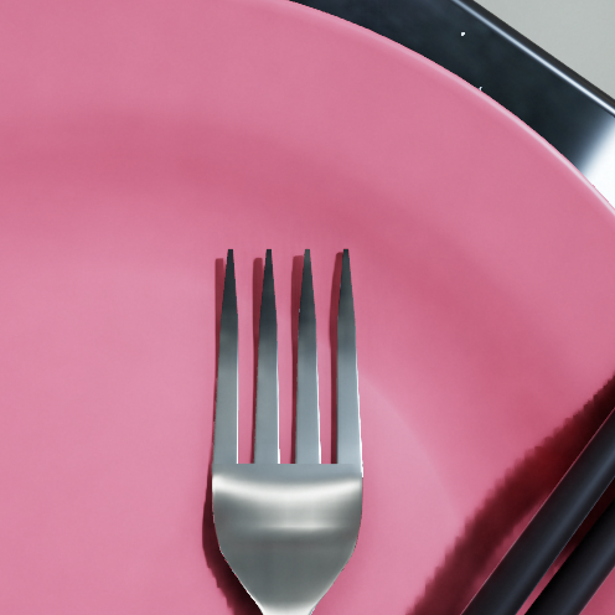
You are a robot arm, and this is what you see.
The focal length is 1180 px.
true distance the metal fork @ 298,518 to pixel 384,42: 7.8 centimeters
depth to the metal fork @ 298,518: 19.8 centimeters
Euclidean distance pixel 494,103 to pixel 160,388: 7.2 centimeters
